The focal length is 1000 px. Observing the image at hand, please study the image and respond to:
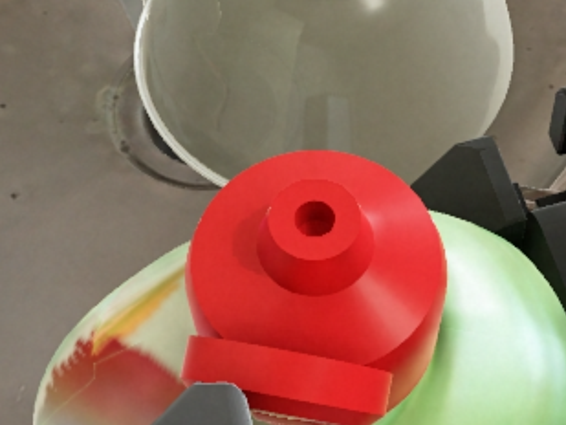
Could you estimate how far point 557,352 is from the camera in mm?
135

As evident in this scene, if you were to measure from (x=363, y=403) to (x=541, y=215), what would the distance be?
0.286ft

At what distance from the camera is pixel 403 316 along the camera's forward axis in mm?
99

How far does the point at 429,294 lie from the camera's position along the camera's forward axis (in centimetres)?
10.0

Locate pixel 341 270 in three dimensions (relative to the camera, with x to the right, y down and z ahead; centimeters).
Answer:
(0.6, 0.6, 9.6)

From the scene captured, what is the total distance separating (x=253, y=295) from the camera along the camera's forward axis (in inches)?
3.91

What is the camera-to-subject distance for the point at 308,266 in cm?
9.5

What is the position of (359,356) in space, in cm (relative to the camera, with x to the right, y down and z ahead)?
(0.8, 1.4, 9.7)

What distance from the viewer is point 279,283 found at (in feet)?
0.32

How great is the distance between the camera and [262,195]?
105 millimetres

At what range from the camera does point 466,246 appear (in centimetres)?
13.4
